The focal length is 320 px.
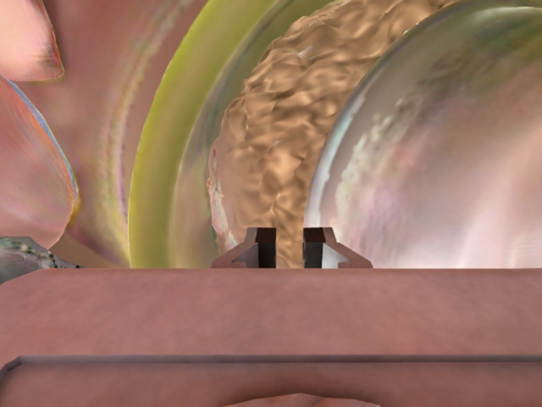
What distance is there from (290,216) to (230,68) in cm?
9.2

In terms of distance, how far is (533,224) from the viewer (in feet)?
0.46

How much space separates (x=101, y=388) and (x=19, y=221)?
17.6 cm

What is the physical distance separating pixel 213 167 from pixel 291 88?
2.63 inches

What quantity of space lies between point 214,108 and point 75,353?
14.6 cm

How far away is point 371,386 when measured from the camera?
7.5 centimetres

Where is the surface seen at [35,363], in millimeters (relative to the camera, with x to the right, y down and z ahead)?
(-60, 40, 84)

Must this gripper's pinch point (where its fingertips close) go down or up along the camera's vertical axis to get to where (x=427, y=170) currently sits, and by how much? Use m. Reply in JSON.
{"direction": "up", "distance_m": 0.031}

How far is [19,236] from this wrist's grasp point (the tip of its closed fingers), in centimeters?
17.3

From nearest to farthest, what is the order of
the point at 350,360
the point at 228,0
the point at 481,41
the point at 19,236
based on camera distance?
the point at 350,360, the point at 228,0, the point at 481,41, the point at 19,236

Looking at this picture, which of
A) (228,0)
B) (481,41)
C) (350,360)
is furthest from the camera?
(481,41)

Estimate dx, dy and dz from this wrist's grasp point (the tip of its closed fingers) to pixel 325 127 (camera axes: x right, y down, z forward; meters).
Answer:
(0.021, -0.061, 0.014)

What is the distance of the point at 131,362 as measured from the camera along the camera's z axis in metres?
0.08

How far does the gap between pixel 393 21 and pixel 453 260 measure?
124 mm

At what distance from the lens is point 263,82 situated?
0.18 m

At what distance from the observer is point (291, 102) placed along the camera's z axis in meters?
0.18

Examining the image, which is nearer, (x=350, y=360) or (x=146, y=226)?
(x=350, y=360)

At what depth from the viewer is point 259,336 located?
0.284 ft

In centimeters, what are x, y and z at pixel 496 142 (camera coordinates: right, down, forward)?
(8.6, -2.3, 12.0)

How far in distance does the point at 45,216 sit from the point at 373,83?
212 mm

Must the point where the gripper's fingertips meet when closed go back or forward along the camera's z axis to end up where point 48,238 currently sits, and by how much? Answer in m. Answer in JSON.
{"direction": "forward", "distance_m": 0.054}

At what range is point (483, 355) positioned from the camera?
7.9 cm

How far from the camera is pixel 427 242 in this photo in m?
0.13

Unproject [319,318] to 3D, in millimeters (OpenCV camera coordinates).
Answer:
(14, 33, 92)

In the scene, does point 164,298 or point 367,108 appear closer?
point 164,298

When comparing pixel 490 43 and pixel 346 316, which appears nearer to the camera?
pixel 346 316

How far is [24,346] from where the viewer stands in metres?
0.09
